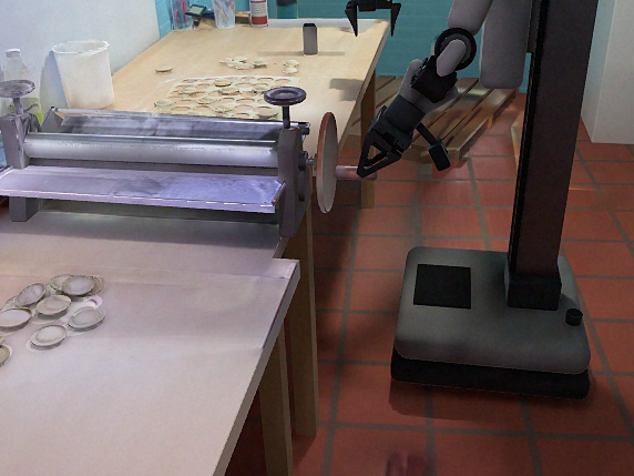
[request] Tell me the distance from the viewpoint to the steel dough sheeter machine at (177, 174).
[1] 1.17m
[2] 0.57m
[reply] 1
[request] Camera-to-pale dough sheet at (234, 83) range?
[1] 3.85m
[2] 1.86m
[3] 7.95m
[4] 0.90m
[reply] 2
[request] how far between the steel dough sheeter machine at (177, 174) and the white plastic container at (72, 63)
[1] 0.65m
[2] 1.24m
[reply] 1
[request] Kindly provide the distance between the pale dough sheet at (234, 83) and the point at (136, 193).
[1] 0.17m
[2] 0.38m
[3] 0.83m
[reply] 3
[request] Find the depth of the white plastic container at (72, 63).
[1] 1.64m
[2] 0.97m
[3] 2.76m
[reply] 1
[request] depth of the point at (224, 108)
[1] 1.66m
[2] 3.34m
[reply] 1
